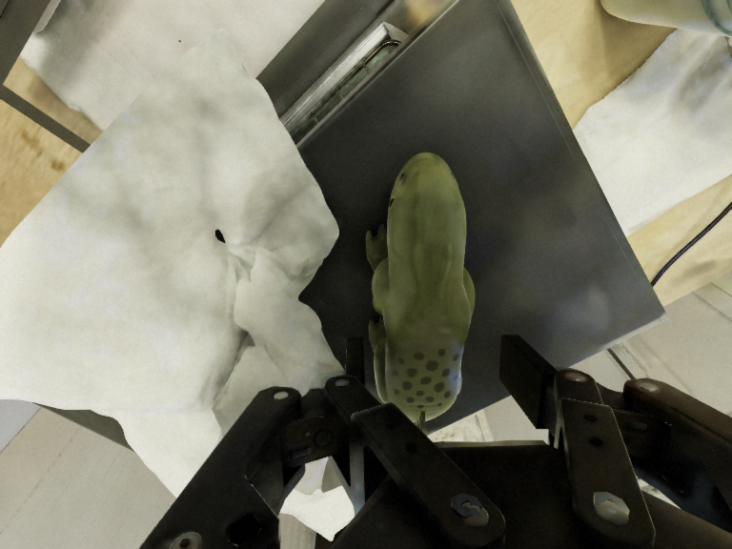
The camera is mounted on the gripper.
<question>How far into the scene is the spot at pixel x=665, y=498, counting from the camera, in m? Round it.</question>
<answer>0.97 meters</answer>
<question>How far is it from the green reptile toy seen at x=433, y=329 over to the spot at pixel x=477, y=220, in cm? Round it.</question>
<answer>7 centimeters</answer>
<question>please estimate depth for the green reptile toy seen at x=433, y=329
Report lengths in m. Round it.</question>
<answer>0.14 meters</answer>
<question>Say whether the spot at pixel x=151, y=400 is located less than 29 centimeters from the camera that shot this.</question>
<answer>yes</answer>
